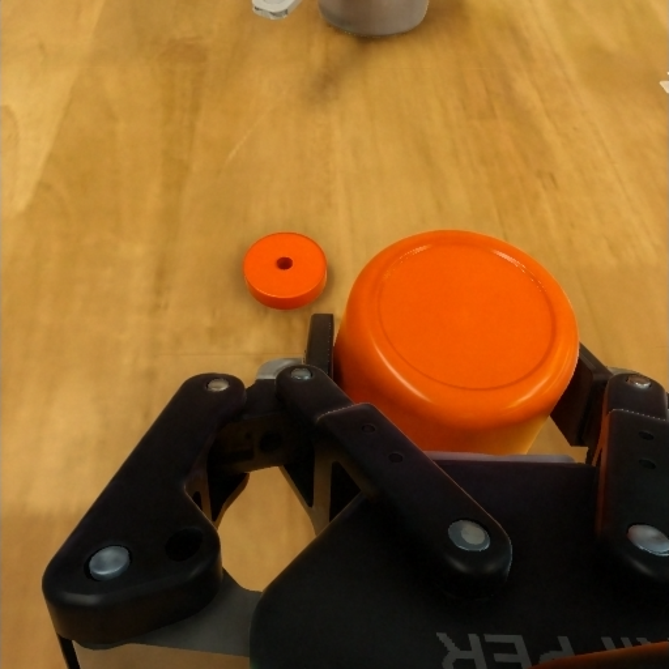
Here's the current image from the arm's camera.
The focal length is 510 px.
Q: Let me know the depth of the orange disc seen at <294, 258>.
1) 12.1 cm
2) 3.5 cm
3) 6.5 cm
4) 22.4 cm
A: 4)
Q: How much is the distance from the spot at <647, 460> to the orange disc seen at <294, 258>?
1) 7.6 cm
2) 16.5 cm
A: 2)
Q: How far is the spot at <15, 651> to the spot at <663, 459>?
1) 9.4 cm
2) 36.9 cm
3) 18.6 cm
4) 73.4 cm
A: 3)
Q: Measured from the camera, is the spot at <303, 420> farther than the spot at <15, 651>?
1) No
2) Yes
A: 1)
